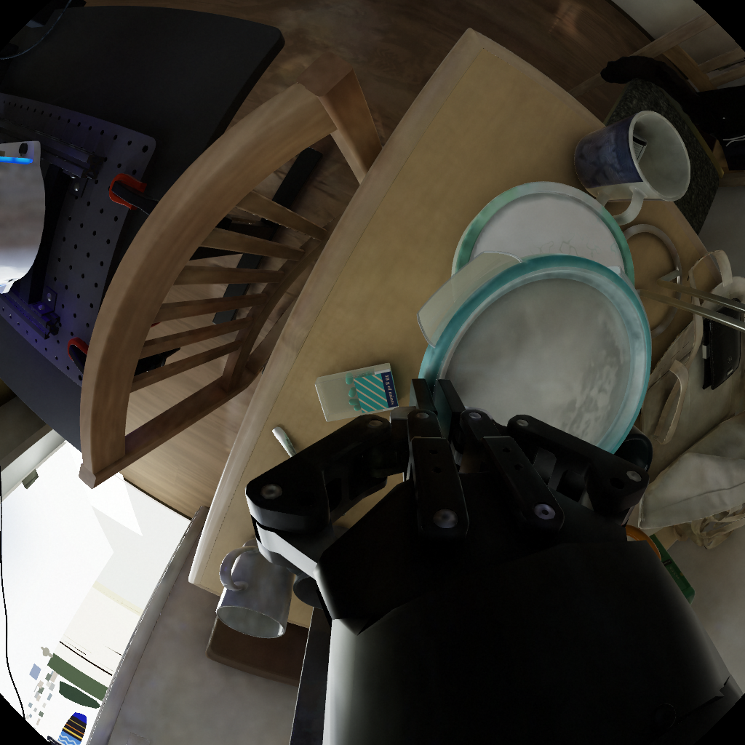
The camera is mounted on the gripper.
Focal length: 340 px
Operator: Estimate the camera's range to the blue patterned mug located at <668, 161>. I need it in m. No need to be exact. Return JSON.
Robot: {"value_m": 0.18}
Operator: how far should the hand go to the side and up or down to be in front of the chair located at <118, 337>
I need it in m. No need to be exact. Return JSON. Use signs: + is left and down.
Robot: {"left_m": 0.24, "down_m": -0.02}
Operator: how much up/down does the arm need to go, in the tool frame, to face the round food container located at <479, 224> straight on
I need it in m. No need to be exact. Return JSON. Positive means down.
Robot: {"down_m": -0.09}
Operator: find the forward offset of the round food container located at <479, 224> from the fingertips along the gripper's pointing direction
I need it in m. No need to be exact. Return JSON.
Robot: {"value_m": 0.08}
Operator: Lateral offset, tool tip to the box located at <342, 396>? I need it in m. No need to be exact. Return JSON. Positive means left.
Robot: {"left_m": 0.06}
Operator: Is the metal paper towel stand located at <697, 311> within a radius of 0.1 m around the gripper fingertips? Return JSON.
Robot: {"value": false}
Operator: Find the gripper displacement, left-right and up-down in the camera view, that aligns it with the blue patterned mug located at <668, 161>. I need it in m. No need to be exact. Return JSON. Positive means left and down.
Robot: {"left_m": -0.24, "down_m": -0.19}
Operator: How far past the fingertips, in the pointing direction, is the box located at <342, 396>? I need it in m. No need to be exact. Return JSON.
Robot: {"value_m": 0.13}
